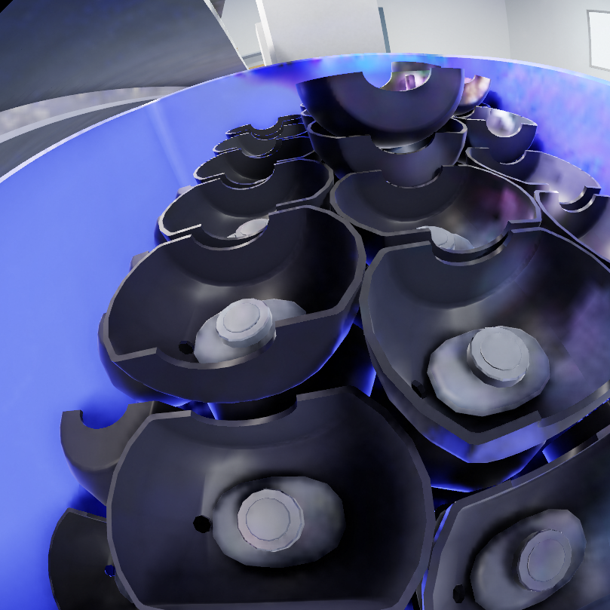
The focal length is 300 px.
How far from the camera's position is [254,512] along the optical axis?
0.242 ft

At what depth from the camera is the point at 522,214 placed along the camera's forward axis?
10.0 cm

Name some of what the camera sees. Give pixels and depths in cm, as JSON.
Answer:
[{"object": "black speaker half shell", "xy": [390, 112], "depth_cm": 10.8}, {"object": "dark grey half shell", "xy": [466, 326], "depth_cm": 9.8}]

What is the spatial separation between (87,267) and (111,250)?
0.033 m

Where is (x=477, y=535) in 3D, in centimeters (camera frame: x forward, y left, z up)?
(6.3, -5.2, -7.0)

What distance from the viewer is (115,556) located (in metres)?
0.048

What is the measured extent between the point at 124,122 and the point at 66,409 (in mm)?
264

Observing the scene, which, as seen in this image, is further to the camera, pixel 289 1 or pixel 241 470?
pixel 289 1

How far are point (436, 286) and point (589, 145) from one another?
16.0 centimetres

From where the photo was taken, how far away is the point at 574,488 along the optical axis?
0.058m

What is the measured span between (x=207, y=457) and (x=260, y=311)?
5.5cm

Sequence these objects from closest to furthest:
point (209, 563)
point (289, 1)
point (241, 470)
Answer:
point (209, 563) < point (241, 470) < point (289, 1)

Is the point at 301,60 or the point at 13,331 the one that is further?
the point at 301,60

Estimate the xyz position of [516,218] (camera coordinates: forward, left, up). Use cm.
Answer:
(10.5, -9.1, 3.9)

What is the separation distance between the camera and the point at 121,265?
0.207 metres

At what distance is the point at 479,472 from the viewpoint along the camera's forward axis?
0.079 m

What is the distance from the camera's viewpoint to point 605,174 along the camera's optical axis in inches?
4.00

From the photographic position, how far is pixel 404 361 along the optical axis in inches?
3.31
